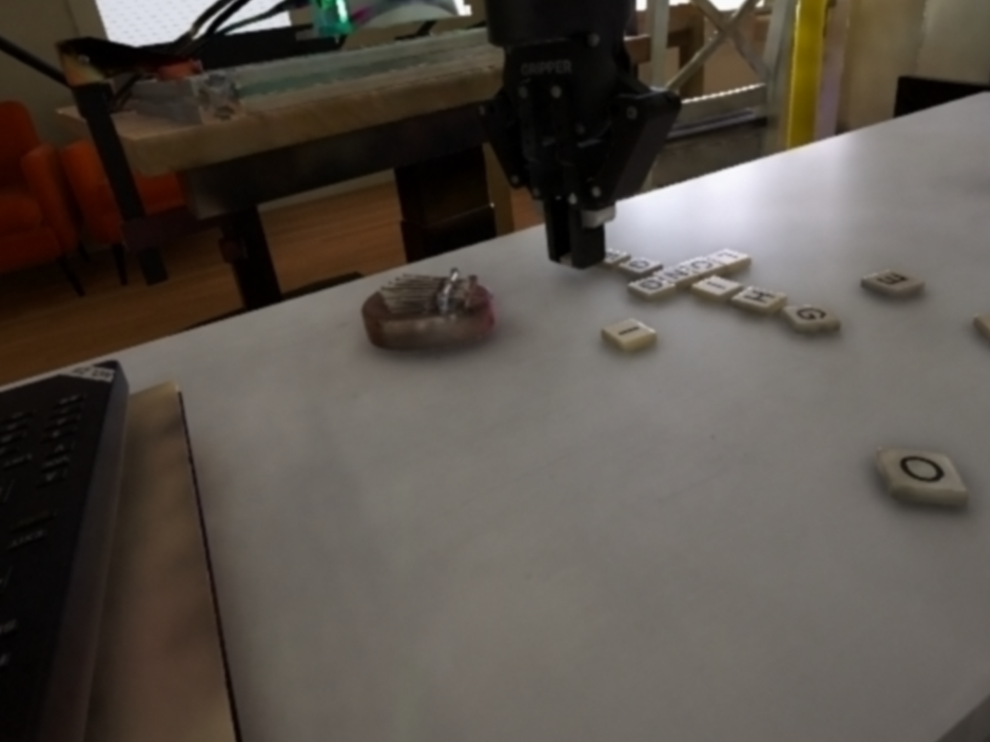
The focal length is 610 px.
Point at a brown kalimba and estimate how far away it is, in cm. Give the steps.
Pixel: (427, 309)
Opposite edges: (362, 317), (493, 303)
Size in pixels = √((493 − 362)² + (317 − 303)²) = 132 px
True size ≈ 6.8 cm
Depth = focal length × true size ÷ size in pixels = 610 × 6.8 ÷ 132 = 31.4 cm
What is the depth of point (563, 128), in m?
0.317
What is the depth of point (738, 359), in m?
0.266
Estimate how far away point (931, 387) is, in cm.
23.0
